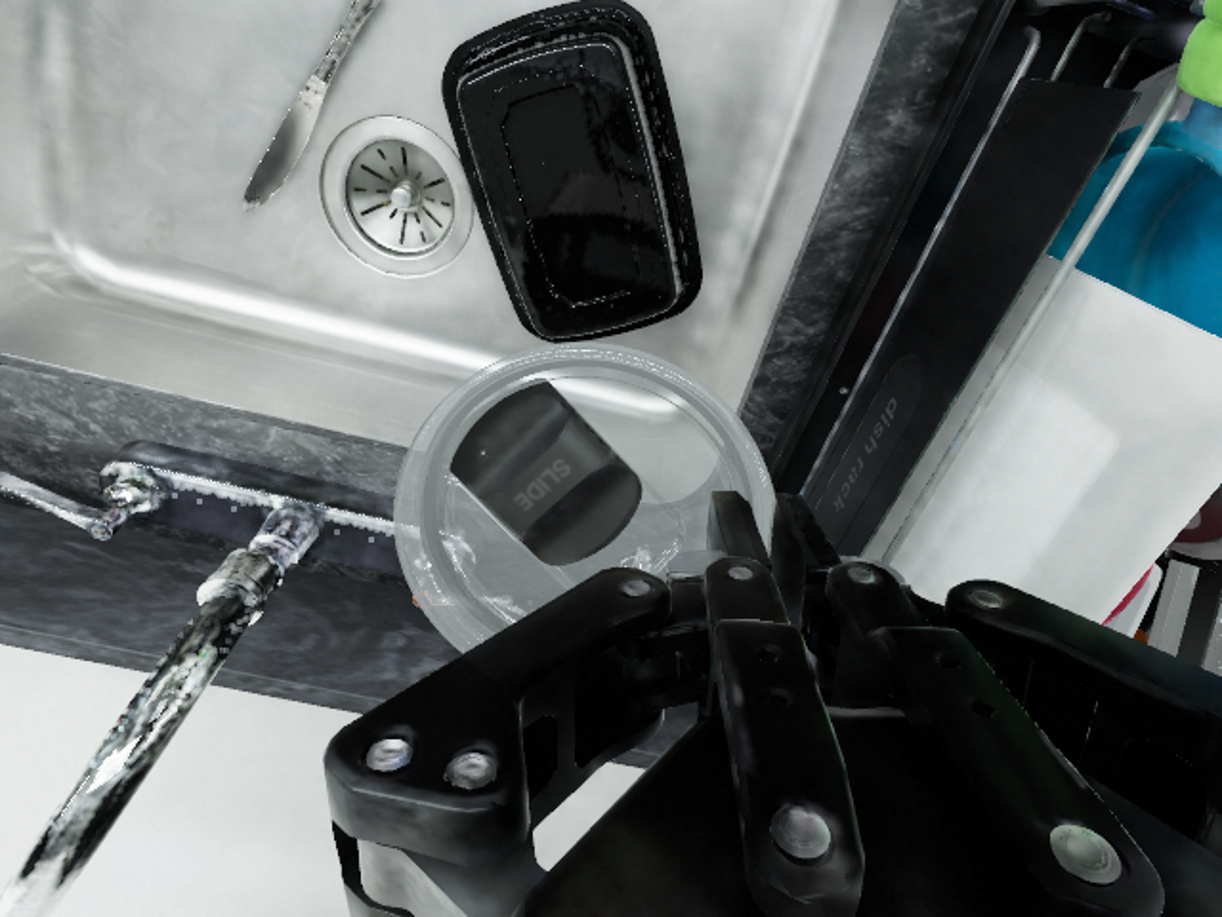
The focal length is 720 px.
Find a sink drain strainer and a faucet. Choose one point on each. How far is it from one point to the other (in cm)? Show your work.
Sink drain strainer: pixel (403, 213), depth ≈ 56.8 cm
Faucet: pixel (149, 734), depth ≈ 22.5 cm
Offset in the image plane ≈ 28.1 cm
Depth offset = 56.8 - 22.5 = 34.3 cm
Distance = √(offset in the image plane² + depth offset²) = √(28.1² + 34.3²) = 44.3 cm
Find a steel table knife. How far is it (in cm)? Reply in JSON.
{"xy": [308, 102], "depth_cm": 50.3}
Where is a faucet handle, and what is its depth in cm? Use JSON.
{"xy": [14, 488], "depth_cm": 42.5}
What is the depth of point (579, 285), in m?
0.514
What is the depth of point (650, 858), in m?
0.072
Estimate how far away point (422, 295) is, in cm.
57.6
